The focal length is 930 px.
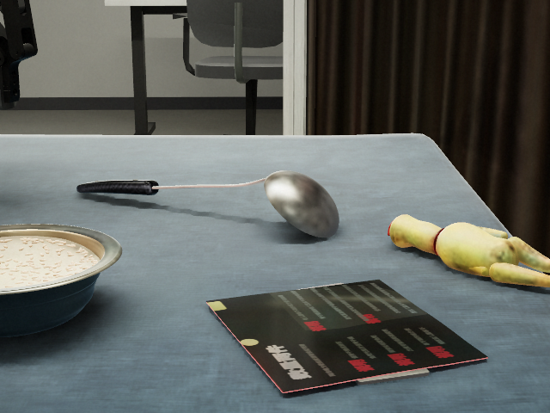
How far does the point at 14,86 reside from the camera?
2.669 feet

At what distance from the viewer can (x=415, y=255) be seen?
684 mm

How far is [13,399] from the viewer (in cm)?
46.2

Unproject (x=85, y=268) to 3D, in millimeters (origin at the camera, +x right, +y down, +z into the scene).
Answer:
(-117, 38, 574)

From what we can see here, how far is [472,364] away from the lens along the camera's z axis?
0.50 m

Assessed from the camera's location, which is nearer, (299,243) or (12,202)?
(299,243)

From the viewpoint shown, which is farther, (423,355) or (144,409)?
(423,355)

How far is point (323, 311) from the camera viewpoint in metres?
0.57

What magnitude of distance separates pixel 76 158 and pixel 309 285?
1.553 ft

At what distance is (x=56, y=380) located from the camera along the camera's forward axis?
1.584 feet

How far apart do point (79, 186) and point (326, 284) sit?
1.055 ft

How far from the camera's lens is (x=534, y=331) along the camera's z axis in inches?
21.33

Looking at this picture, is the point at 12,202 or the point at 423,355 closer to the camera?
the point at 423,355

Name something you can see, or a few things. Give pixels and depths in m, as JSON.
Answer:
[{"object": "yellow rubber chicken", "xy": [475, 241], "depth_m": 0.634}, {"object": "printed leaflet", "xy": [381, 320], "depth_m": 0.552}, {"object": "silver ladle", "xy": [294, 196], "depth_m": 0.716}, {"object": "metal bowl", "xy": [66, 298], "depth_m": 0.536}]

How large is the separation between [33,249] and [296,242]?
0.20 meters

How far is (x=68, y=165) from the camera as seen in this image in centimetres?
98.4

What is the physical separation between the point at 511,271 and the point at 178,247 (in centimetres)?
24.6

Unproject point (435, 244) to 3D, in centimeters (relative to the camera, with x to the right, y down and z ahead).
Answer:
(11.4, 2.7, 66.5)
